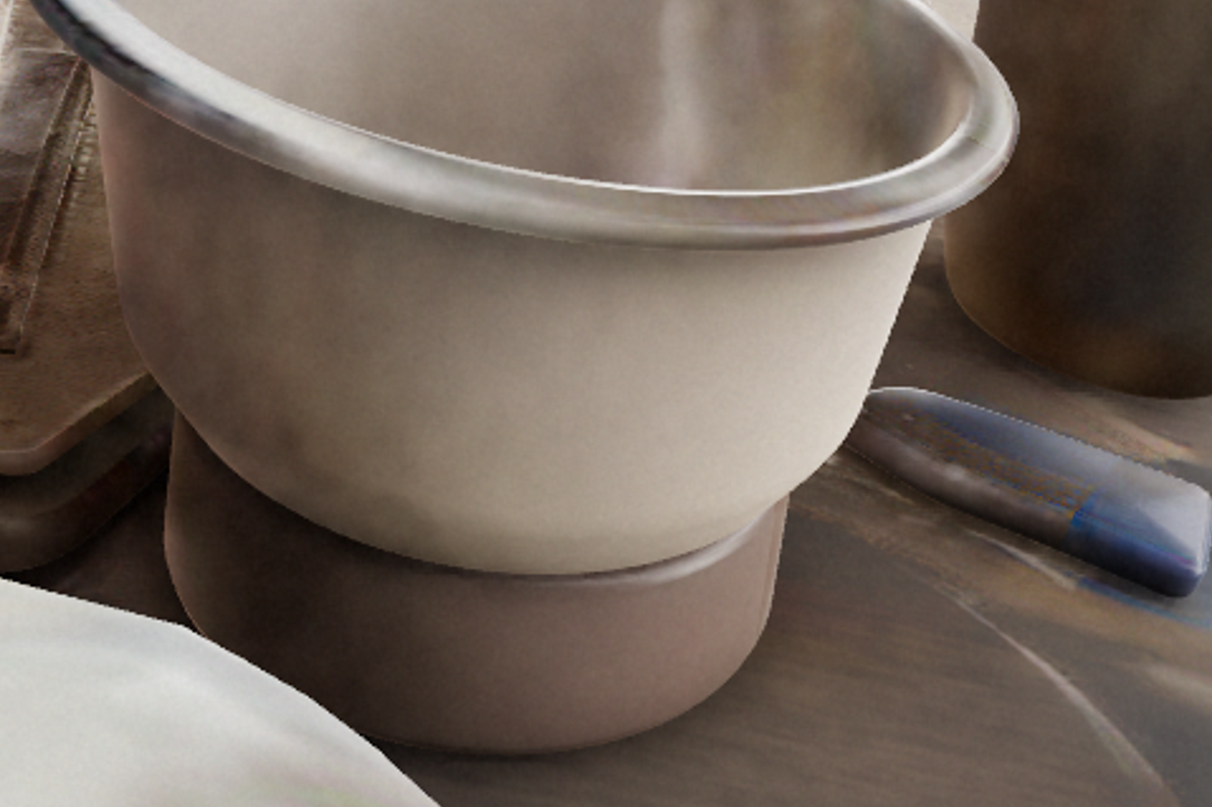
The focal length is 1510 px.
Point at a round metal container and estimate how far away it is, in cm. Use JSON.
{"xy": [454, 236], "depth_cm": 17.2}
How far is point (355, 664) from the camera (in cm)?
22.5
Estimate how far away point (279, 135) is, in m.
0.16
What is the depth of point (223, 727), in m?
0.11
